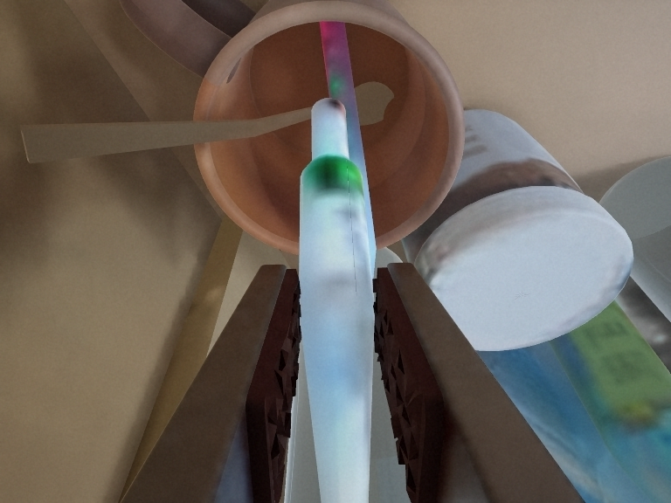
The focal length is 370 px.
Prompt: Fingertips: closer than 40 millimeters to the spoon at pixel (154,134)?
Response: No.

